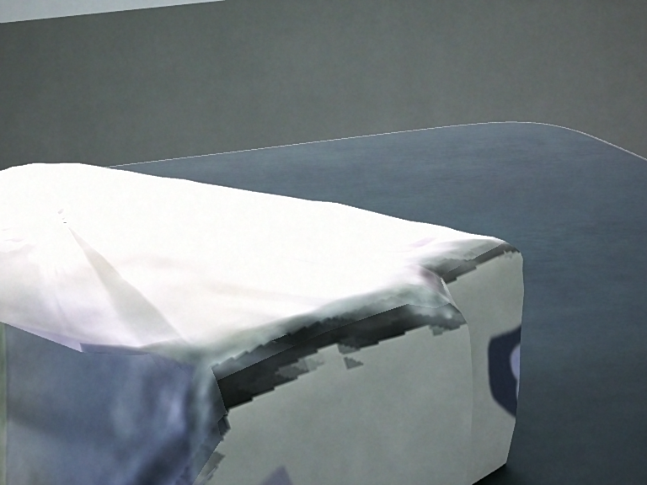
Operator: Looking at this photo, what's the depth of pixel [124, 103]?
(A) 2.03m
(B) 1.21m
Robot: A
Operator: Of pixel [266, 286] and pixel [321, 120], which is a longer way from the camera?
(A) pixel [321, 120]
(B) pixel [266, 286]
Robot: A
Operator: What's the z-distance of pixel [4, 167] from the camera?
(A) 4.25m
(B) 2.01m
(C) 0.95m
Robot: B
